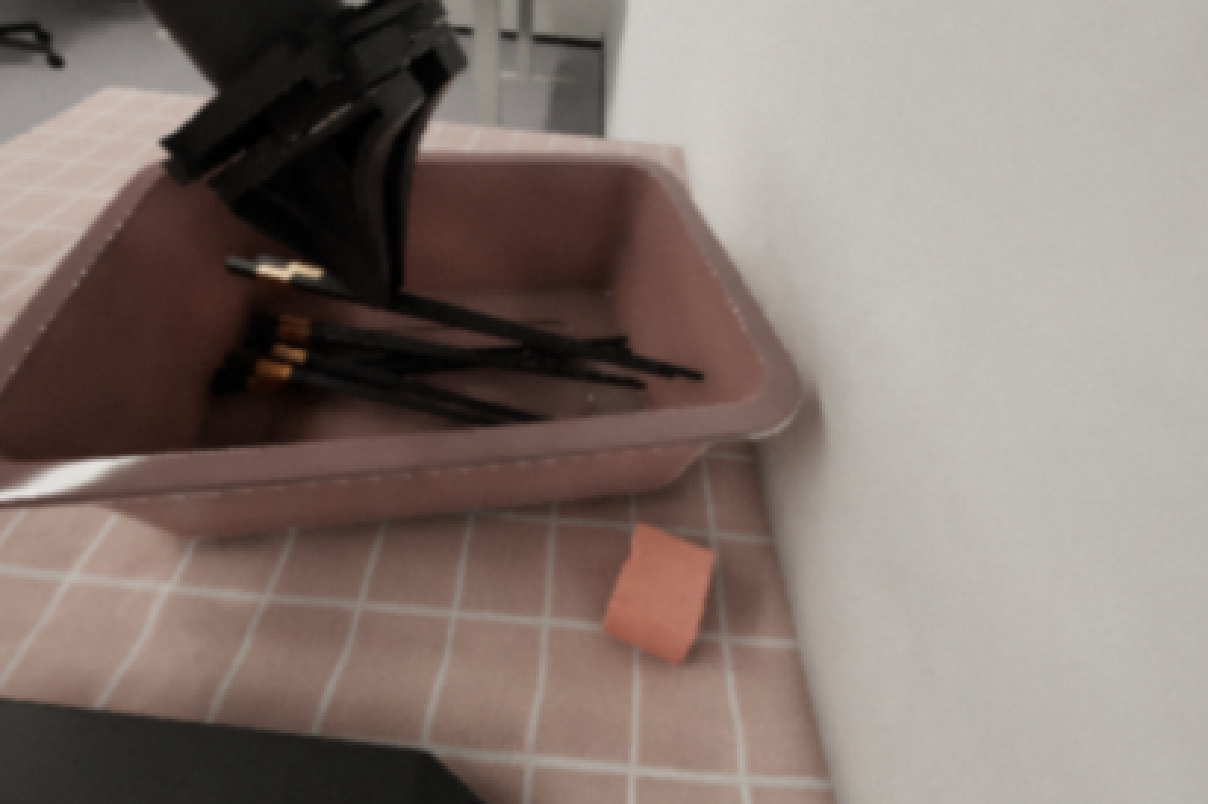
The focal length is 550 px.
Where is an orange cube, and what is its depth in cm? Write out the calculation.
Location: (661, 608)
Opposite edges: (642, 649), (681, 539)
Apparent span = √((681 - 642)² + (649 - 539)²) = 117 px
Physical span ≈ 4.6 cm
Distance from the camera = focal length · physical span / apparent span = 550 · 4.6 / 117 = 21.6 cm
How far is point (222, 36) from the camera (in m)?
0.177
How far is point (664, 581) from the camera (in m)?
0.216
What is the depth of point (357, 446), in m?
0.183
